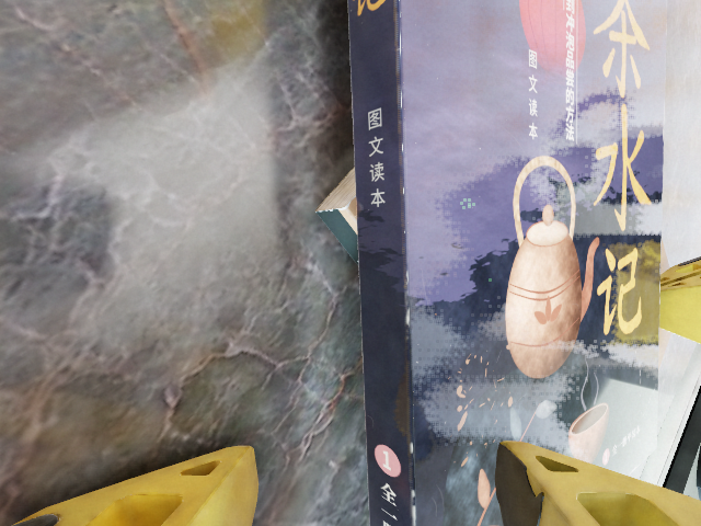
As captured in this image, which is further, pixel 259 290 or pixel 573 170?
pixel 573 170

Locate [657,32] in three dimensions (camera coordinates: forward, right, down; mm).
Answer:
(159, 119, -89)

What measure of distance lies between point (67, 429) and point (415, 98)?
90mm

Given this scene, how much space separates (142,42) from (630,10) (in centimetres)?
15.8

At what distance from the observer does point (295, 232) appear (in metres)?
0.100

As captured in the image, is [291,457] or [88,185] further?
[291,457]

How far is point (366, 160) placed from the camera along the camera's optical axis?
0.090m

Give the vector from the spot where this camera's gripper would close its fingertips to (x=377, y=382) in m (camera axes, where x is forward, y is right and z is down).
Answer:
(0.003, 0.001, -0.016)

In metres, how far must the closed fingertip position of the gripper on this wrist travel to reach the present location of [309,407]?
0.022

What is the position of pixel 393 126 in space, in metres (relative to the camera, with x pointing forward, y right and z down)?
(0.082, 0.009, -0.027)

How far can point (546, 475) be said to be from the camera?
0.070 m

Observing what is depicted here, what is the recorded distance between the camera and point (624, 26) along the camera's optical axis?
14.1cm

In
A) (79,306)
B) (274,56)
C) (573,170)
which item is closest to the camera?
(79,306)

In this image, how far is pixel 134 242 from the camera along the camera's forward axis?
0.257ft

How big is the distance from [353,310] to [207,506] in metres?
0.058

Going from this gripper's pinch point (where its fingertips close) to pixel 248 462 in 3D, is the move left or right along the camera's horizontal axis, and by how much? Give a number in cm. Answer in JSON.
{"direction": "left", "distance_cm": 2.6}

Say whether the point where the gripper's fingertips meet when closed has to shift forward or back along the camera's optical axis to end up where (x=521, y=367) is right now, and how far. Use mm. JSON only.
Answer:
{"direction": "forward", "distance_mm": 21}

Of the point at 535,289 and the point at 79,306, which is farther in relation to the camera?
the point at 535,289

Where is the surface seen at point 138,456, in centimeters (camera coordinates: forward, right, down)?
(8.0, -4.1, 3.8)

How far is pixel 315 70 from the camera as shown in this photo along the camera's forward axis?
101 millimetres

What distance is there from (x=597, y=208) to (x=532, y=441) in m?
0.076

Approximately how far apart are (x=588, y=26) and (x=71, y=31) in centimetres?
13.7

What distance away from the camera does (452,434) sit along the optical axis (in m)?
0.095

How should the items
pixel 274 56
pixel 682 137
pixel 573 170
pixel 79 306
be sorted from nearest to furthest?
1. pixel 79 306
2. pixel 274 56
3. pixel 573 170
4. pixel 682 137

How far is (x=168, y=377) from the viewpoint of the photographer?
0.083 m

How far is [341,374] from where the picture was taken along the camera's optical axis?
0.110 metres
